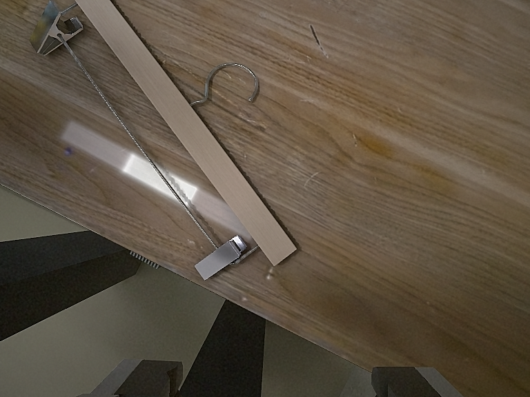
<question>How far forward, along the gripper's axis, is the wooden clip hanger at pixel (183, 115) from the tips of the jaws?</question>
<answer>20.9 centimetres</answer>
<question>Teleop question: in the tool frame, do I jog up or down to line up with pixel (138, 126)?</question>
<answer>up</answer>
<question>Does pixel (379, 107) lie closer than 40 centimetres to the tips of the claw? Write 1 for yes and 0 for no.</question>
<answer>1</answer>
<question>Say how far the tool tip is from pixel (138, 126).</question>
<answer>29.3 centimetres</answer>
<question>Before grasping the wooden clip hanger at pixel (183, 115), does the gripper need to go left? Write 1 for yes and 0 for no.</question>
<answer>1</answer>
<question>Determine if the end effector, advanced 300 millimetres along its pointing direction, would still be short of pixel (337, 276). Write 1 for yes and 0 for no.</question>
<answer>0</answer>
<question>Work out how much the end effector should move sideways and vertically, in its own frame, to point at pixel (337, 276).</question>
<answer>6.4 centimetres right and 2.2 centimetres down</answer>
